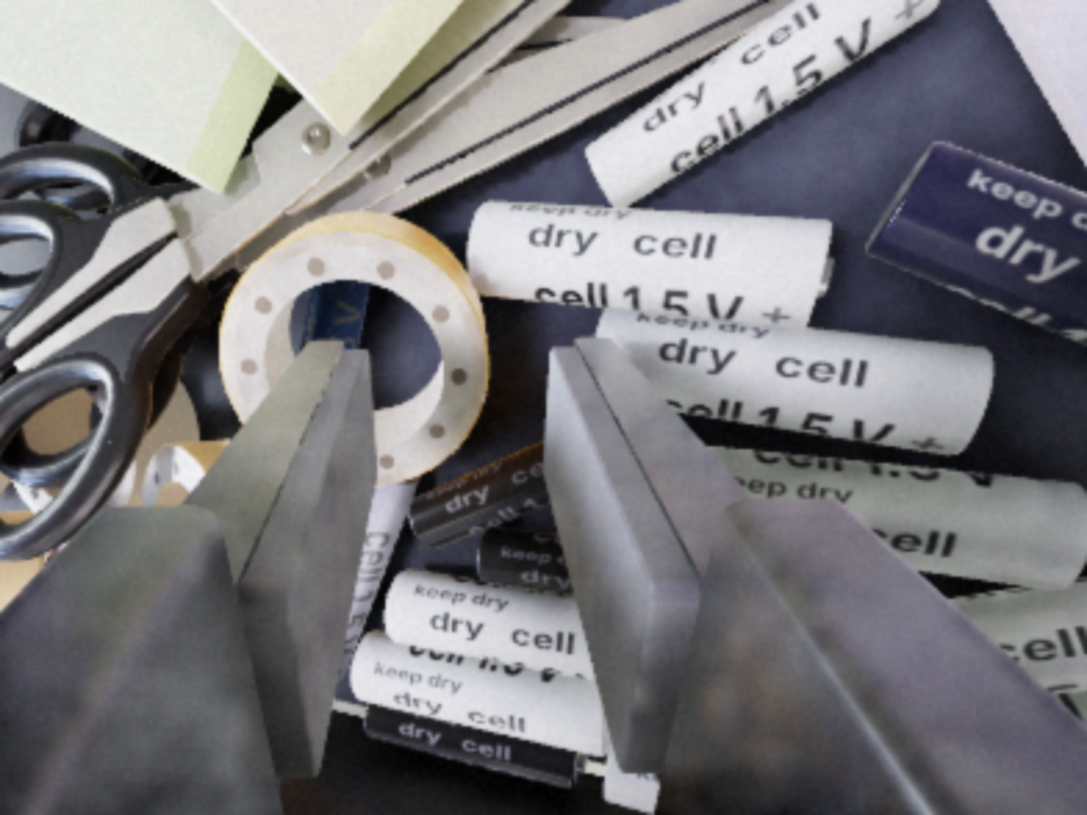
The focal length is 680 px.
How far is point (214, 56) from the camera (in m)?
0.099
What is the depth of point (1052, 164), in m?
0.086
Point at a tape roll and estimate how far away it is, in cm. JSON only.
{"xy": [395, 259], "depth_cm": 9.5}
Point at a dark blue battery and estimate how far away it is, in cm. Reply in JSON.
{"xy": [949, 209], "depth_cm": 7.9}
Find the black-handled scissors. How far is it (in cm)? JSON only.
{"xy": [120, 259], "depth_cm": 11.3}
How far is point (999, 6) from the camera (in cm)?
8.2
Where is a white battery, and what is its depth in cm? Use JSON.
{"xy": [641, 270], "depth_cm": 9.4}
